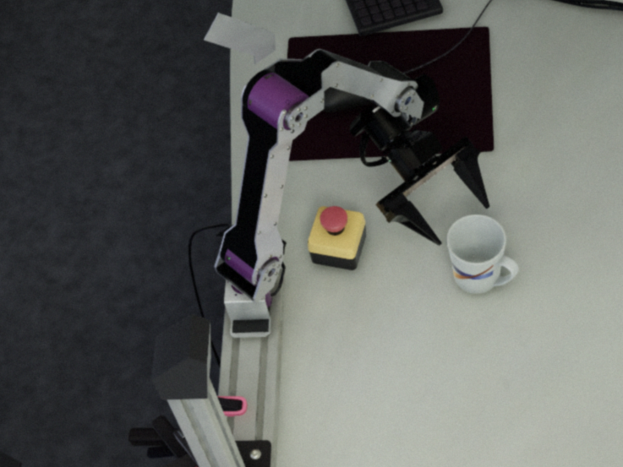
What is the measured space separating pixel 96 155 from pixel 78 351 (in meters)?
0.525

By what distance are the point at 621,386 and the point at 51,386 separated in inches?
53.87

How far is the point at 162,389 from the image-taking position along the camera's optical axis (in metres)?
1.285

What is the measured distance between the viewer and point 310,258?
1854 millimetres

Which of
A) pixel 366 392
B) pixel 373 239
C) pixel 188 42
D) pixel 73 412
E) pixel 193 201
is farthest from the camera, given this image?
pixel 188 42

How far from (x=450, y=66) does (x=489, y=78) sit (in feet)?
0.226

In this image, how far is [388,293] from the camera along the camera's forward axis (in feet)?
5.925

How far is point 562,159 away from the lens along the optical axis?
1.898 m

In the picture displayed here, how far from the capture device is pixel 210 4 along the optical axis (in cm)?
318.2

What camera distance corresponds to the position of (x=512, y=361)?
172.3cm

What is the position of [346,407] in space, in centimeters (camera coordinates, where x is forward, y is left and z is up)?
(171.6, -4.8, -24.2)

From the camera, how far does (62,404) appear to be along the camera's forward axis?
2.609 m

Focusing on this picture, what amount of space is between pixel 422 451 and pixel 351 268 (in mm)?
304

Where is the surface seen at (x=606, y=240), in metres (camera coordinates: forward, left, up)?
(1.810, -0.437, -0.010)

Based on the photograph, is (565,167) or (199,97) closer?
(565,167)

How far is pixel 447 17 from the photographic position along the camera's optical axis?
6.831 feet

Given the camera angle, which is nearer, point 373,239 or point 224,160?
point 373,239
